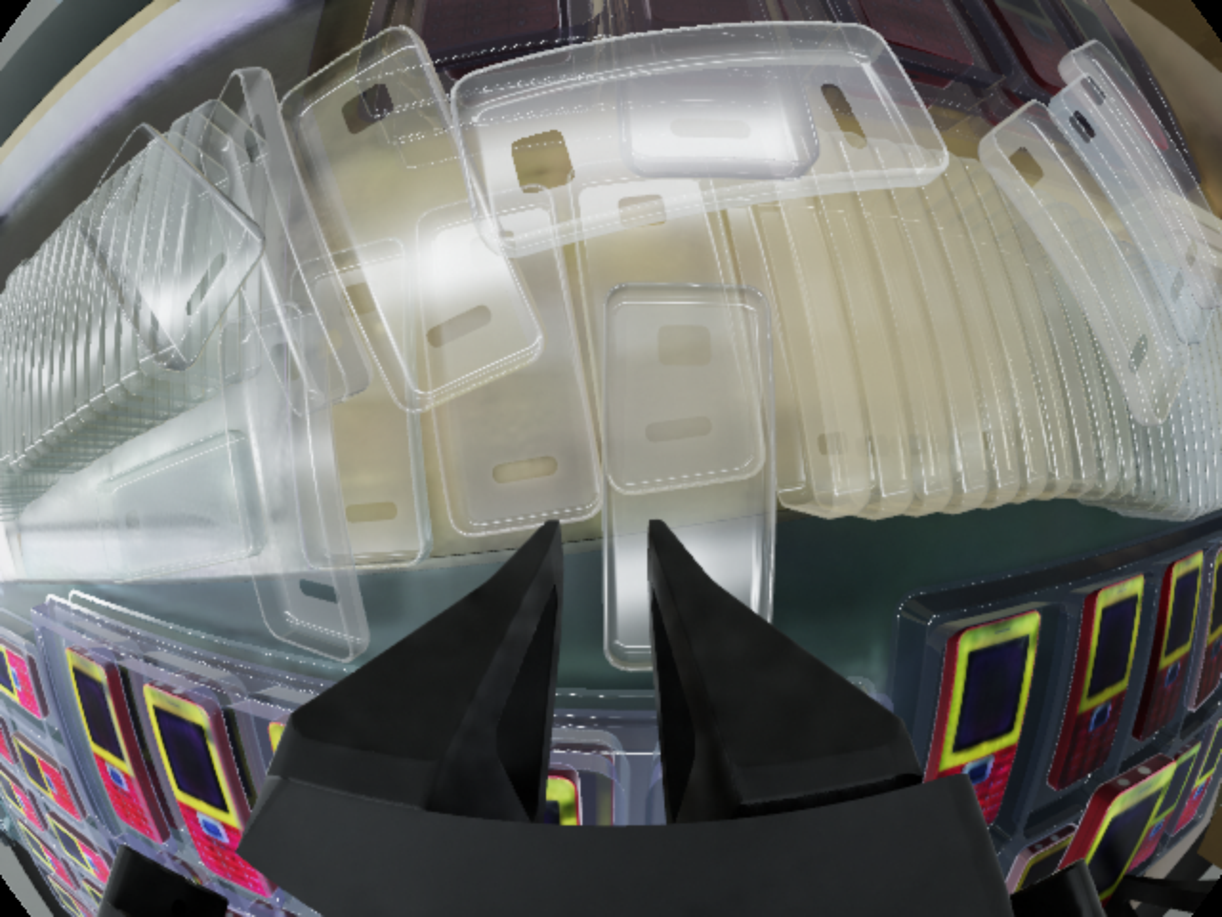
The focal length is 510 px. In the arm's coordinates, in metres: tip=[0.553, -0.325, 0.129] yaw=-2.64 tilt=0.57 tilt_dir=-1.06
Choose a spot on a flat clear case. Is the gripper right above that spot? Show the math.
Flat clear case: pixel (382, 172)
Spot straight below the gripper: (610, 517)
Gap right in the image ≈ -0.072 m
Gap up in the image ≈ 0.114 m
Image right, in the arm's axes = (cos(yaw), sin(yaw)) = (cos(-2.64), sin(-2.64)) = (-0.877, -0.481)
Image up, in the arm's axes = (-sin(yaw), cos(yaw)) = (0.481, -0.877)
Move = gap right * image right + gap up * image up = -0.072 * (-0.877, -0.481) + 0.114 * (0.481, -0.877) = (0.118, -0.065) m
Target = tip + move = (0.553, -0.325) + (0.118, -0.065) = (0.671, -0.390) m
Length of the move = sqrt(0.118^2 + (-0.065)^2) = 0.135 m
Lined up (within 0.02 m)? 0.135 >= 0.02, so no
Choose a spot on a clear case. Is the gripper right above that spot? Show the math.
Clear case: pixel (294, 470)
Spot straight below the gripper: (610, 517)
Gap right in the image ≈ -0.113 m
Gap up in the image ≈ 0.016 m
Image right, in the arm's axes = (cos(yaw), sin(yaw)) = (cos(-2.64), sin(-2.64)) = (-0.877, -0.481)
Image up, in the arm's axes = (-sin(yaw), cos(yaw)) = (0.481, -0.877)
Move = gap right * image right + gap up * image up = -0.113 * (-0.877, -0.481) + 0.016 * (0.481, -0.877) = (0.107, 0.040) m
Target = tip + move = (0.553, -0.325) + (0.107, 0.040) = (0.660, -0.285) m
Length of the move = sqrt(0.107^2 + 0.040^2) = 0.114 m
Lined up (within 0.02 m)? 0.114 >= 0.02, so no
